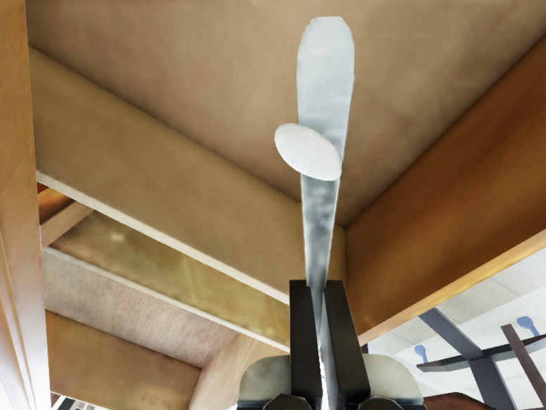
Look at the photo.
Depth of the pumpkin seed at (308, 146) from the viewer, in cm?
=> ~6.2cm
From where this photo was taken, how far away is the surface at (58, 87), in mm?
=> ~237mm
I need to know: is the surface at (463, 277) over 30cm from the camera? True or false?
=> false
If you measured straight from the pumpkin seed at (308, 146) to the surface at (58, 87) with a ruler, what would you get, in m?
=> ~0.277m
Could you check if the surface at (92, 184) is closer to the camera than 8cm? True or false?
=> false
